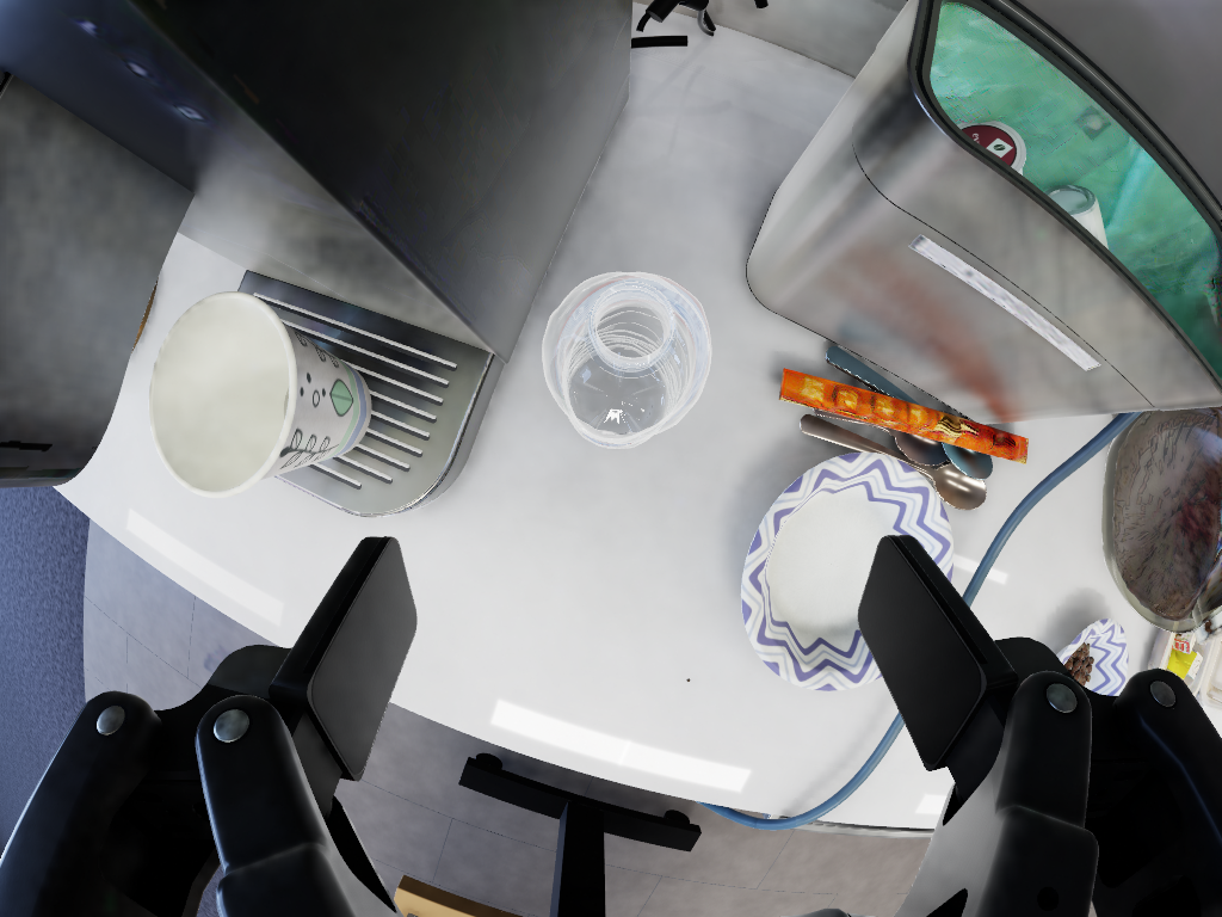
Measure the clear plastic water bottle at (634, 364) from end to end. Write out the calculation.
Physical span ≈ 5.9 cm
Edges: (587, 279), (669, 427)
Span in pixels = √((669 − 587)² + (427 − 279)²) = 169 px
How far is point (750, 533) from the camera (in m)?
0.336
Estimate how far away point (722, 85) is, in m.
0.338
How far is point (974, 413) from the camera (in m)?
0.322
